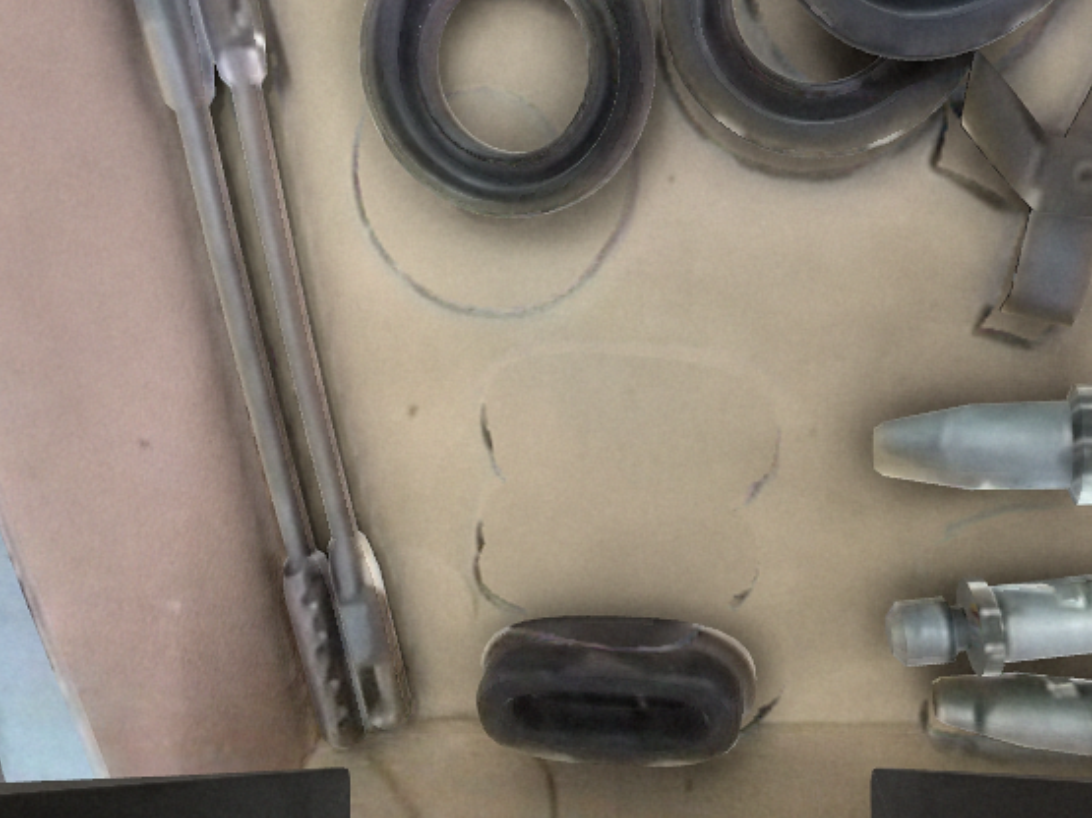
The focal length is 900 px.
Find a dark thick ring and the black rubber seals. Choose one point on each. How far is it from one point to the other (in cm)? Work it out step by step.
Dark thick ring: pixel (683, 667), depth ≈ 15.1 cm
Black rubber seals: pixel (725, 67), depth ≈ 13.1 cm
Offset across the image ≈ 9.4 cm
Depth offset = 15.1 - 13.1 = 2.0 cm
Straight-line distance = √(offset across the image² + depth offset²) = √(9.4² + 2.0²) = 9.6 cm
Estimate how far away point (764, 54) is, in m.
0.134
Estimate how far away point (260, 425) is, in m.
0.159
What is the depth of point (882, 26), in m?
0.116
